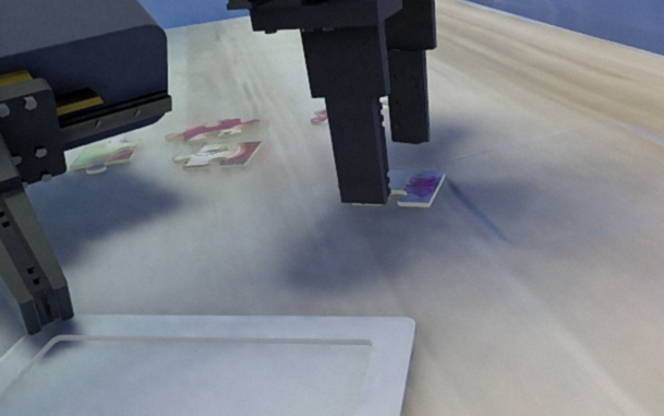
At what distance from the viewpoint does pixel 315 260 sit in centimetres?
21.5

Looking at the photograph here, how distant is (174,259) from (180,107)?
0.206 m

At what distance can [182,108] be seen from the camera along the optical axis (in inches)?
16.21

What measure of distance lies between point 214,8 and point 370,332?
646 millimetres

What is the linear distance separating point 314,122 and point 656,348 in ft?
0.726

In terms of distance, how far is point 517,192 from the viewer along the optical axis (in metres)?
0.240

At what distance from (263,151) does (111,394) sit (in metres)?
0.174

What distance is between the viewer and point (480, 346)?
0.536 ft

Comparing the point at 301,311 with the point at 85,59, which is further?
the point at 85,59

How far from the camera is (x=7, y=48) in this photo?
211mm

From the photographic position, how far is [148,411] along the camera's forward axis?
0.155 metres

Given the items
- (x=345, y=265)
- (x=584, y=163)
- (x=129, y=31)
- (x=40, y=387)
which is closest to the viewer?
(x=40, y=387)

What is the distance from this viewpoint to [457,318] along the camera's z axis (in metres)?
0.175

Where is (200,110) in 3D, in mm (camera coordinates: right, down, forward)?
(-79, -58, 402)

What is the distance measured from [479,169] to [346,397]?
14.0 centimetres

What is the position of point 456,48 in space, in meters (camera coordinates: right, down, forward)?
(0.088, -0.112, 0.465)

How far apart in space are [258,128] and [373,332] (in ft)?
0.679

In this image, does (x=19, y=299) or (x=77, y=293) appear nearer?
(x=19, y=299)

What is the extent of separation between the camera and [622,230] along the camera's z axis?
0.205 metres

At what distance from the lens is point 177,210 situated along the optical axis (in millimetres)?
268

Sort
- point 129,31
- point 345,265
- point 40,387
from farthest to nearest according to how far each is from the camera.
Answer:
point 129,31 → point 345,265 → point 40,387

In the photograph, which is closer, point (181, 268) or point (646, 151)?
point (181, 268)

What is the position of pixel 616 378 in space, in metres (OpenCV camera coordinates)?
(0.064, 0.038, 0.146)
